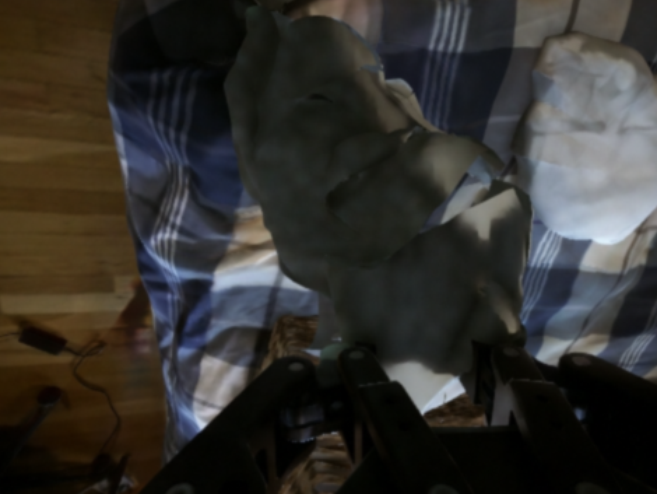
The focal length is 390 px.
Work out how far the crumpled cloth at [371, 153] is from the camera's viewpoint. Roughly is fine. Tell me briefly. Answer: 6 inches from the camera.
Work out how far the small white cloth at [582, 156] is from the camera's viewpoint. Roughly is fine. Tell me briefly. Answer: 17 inches from the camera.
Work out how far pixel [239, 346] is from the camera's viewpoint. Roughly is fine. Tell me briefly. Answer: 22 inches from the camera.
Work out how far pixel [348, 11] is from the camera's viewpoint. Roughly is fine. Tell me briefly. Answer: 15 inches from the camera.
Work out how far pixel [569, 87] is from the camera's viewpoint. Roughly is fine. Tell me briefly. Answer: 15 inches from the camera.
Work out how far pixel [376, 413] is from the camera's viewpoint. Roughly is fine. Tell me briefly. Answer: 3 inches from the camera.
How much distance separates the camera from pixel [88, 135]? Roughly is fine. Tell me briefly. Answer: That's 38 inches.
